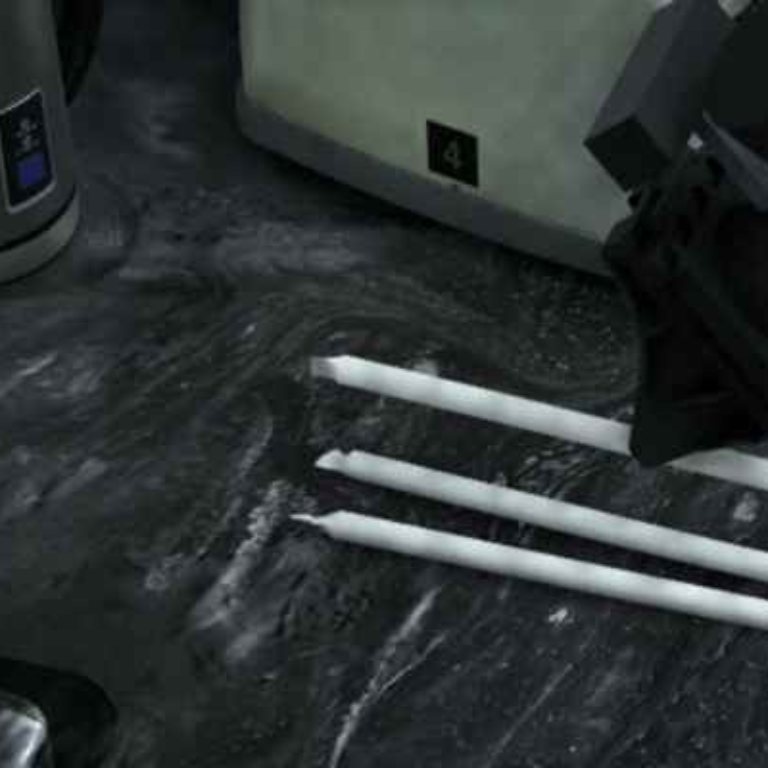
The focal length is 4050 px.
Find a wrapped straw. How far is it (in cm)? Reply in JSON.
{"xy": [557, 427], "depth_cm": 161.3}
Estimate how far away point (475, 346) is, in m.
1.714
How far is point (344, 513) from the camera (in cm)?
161.9
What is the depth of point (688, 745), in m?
1.530
